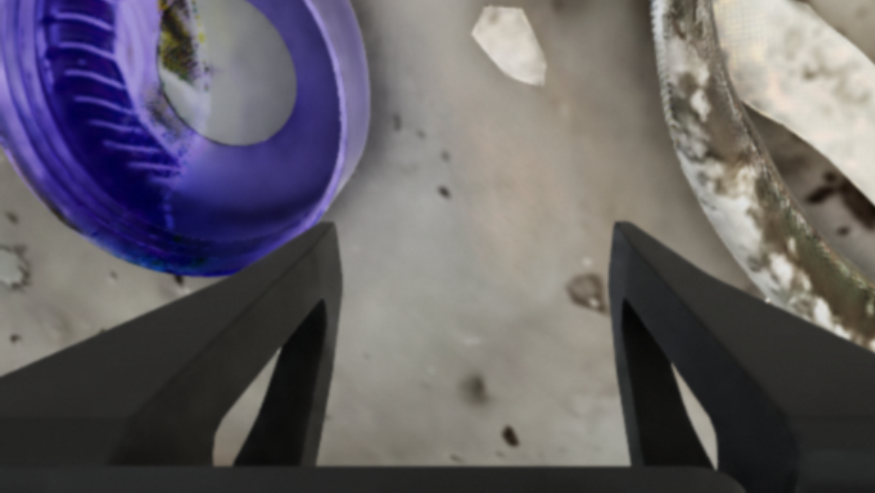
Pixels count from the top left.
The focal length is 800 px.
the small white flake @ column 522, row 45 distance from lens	21 centimetres
